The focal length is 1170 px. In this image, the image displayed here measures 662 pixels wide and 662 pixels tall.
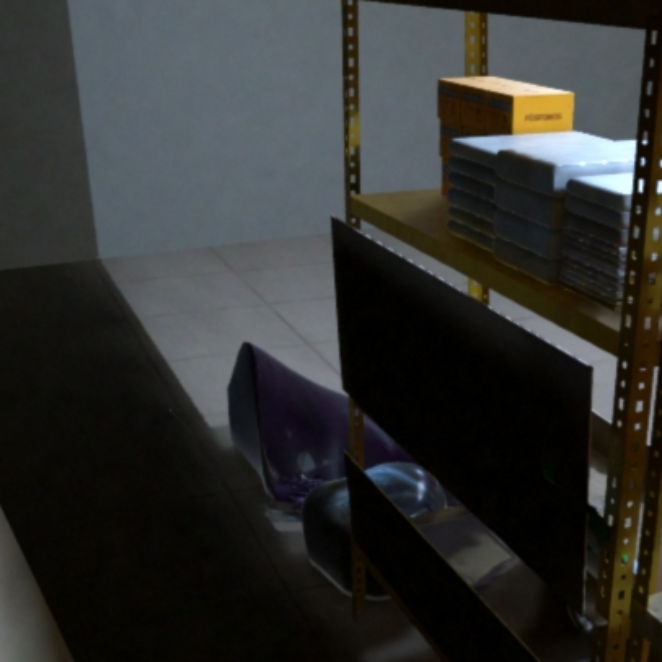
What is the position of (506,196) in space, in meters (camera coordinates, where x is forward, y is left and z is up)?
(1.589, -0.238, 0.182)

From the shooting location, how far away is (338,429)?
300.8 centimetres

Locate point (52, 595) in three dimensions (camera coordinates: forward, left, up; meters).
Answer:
(2.549, 0.601, -0.575)

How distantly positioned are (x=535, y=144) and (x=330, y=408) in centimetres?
143.7

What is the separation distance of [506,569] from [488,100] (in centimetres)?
86.4

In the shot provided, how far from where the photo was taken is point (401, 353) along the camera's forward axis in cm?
186.8

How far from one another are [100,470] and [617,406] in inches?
83.16

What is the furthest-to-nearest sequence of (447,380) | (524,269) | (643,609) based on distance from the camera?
1. (447,380)
2. (524,269)
3. (643,609)

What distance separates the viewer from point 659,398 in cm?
124.4

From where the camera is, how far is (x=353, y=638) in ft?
7.677

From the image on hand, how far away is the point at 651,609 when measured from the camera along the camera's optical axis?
1312 millimetres

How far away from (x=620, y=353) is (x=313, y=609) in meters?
1.339

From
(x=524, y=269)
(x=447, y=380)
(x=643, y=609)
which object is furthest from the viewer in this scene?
(x=447, y=380)

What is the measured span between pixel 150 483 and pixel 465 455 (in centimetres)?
157.5

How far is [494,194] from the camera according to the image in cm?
162.1

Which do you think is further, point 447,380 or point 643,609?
point 447,380

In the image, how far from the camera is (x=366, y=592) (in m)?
2.472

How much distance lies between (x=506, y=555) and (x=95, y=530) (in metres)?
1.105

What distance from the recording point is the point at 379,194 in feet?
6.928

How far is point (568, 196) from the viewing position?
148.9 cm

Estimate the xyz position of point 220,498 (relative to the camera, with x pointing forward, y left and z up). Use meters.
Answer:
(2.993, 0.281, -0.428)
